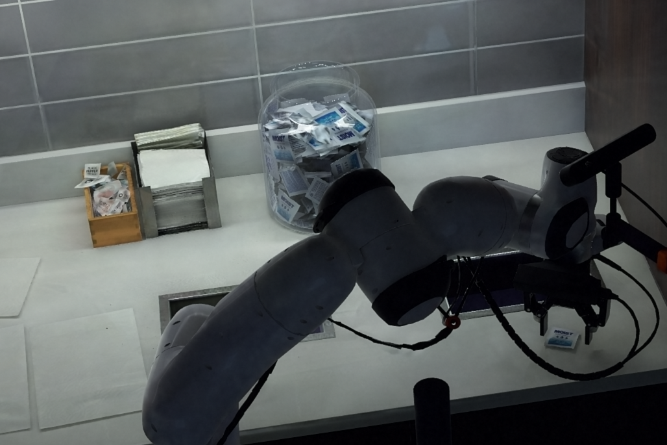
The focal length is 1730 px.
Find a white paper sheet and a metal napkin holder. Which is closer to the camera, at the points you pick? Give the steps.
White paper sheet: at (65, 386), depth: about 282.9 cm
Metal napkin holder: at (150, 214), depth: about 313.5 cm
Depths: 282.9 < 313.5
Answer: white paper sheet
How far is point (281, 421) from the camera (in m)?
2.728
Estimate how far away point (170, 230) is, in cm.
317.4
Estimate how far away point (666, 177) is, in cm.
280.3
